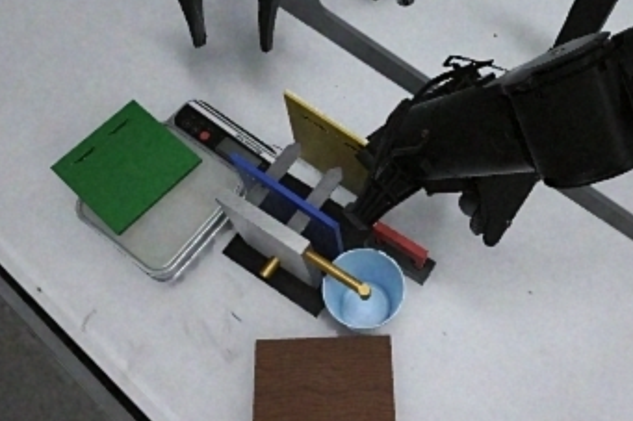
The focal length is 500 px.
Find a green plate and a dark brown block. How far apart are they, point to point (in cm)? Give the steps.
Green plate: pixel (121, 182), depth ≈ 54.5 cm
Dark brown block: pixel (316, 394), depth ≈ 46.1 cm
Offset across the image ≈ 30.0 cm
Depth offset = 54.5 - 46.1 = 8.4 cm
Total distance = √(offset across the image² + depth offset²) = √(30.0² + 8.4²) = 31.2 cm
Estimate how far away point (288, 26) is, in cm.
66.1
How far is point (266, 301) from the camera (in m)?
0.539
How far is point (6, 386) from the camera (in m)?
0.426
